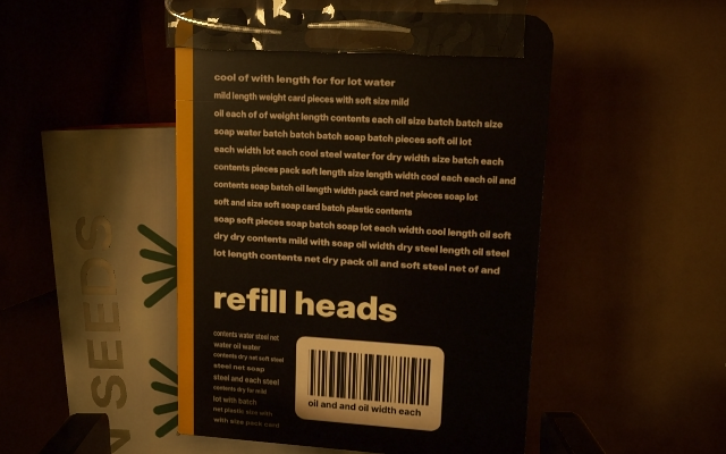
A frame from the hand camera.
What's the camera depth reading for the spot at pixel 673,421?
A) 10.8 cm
B) 5.0 cm
C) 23.1 cm
C
How far away from the fingertips is the spot at pixel 608,335?
A) 5.7 cm
B) 9.2 cm
B
How far is the spot at pixel 178,433 from the end of the gripper fingers?
A) 4.3 cm
B) 7.0 cm
A
Relative to the gripper, is the spot at pixel 673,421 on the left?
A) No
B) Yes
A
